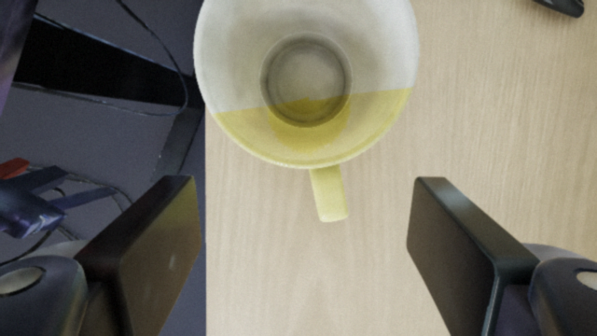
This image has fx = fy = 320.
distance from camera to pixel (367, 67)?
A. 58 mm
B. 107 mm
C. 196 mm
C. 196 mm
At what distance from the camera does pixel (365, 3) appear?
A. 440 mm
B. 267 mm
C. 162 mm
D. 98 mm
C. 162 mm
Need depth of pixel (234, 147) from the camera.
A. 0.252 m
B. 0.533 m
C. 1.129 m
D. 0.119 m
A. 0.252 m
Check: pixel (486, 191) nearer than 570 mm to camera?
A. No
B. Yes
B. Yes
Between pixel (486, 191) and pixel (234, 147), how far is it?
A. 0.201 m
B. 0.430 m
A. 0.201 m
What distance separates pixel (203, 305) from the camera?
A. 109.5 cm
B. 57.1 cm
A. 109.5 cm
